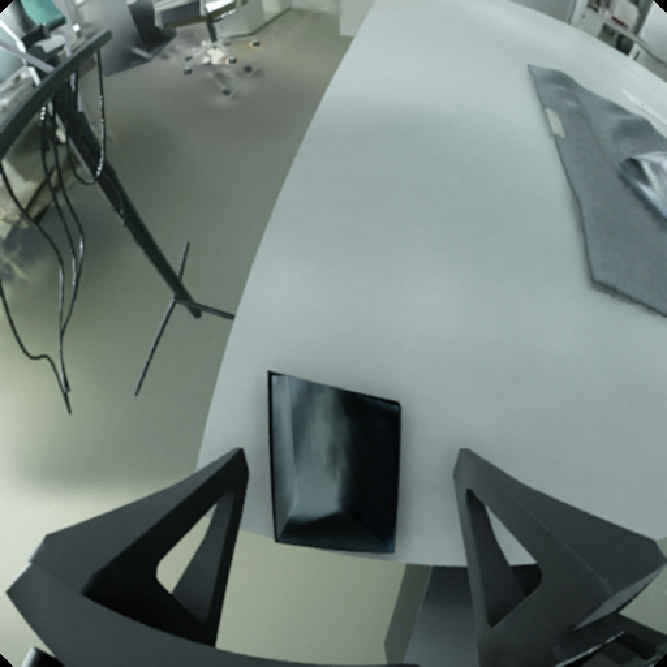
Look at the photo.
Q: Pick the nearer of the spot at pixel x=524, y=253 and the spot at pixel x=314, y=456.
A: The spot at pixel x=314, y=456
Q: Between the spot at pixel x=341, y=209 and the spot at pixel x=229, y=412, which is further from where the shot was taken?
A: The spot at pixel x=341, y=209
Q: Tell me the distance from the viewpoint to the spot at pixel x=481, y=437. Measure in mm.
A: 122 millimetres
Q: Estimate depth: the spot at pixel x=210, y=588. Measure in mm.
A: 70 millimetres
Q: What's the as-the-crow-flies distance from the spot at pixel x=229, y=412 to the spot at pixel x=481, y=437? Measure in mm.
A: 109 millimetres
Q: How far away from the viewer does the spot at pixel x=298, y=244 sit? Measure in mm.
A: 156 millimetres
